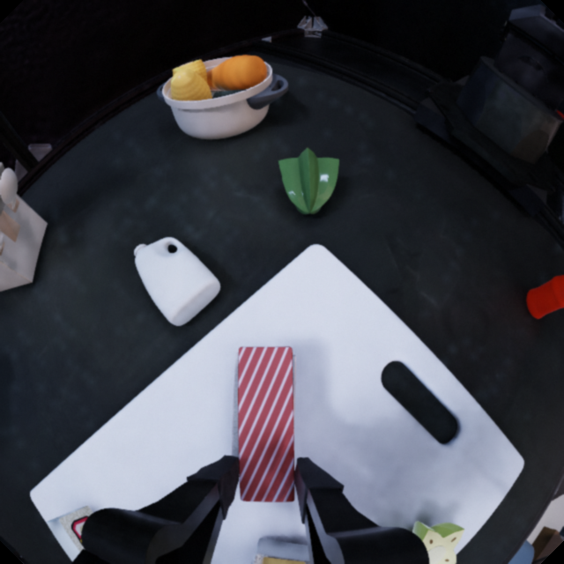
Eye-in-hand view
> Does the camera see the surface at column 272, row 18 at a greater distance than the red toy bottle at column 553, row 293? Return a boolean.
True
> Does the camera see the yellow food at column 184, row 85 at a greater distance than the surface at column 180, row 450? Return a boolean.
True
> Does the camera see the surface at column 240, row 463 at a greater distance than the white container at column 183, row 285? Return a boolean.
False
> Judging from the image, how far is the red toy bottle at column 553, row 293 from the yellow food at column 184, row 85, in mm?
369 millimeters.
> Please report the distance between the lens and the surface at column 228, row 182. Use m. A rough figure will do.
0.22 meters.
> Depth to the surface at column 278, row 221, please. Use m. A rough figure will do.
0.20 meters.
